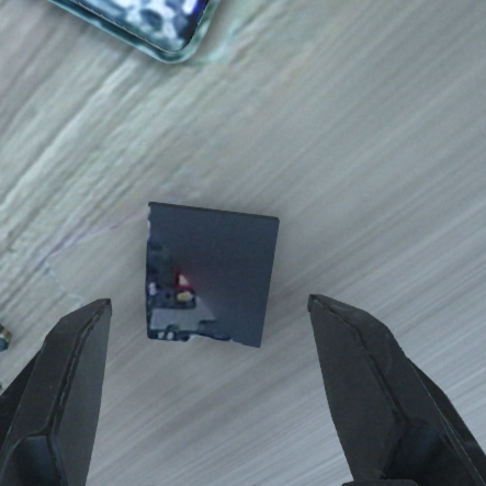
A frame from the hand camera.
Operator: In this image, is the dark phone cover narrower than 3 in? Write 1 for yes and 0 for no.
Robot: 1
